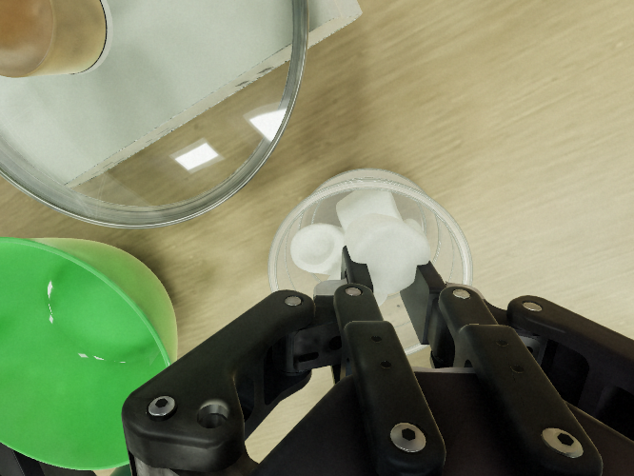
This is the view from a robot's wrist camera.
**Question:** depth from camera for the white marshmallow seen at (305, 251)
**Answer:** 8.7 inches.

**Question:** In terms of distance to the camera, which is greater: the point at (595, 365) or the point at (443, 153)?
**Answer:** The point at (443, 153).

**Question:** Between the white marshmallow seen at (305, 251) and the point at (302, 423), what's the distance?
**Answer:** 5.6 inches.

